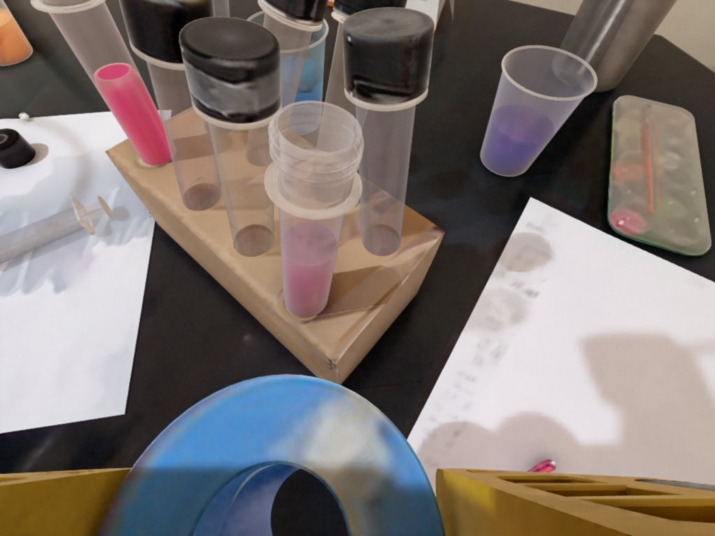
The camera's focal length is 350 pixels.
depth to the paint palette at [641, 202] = 0.298 meters
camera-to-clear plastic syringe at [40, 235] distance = 0.259 meters
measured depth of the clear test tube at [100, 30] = 0.158 meters
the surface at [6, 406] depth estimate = 0.212 meters
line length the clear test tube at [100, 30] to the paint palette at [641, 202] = 0.390 meters
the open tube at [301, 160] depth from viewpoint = 0.089 meters
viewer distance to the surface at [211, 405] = 0.063 meters
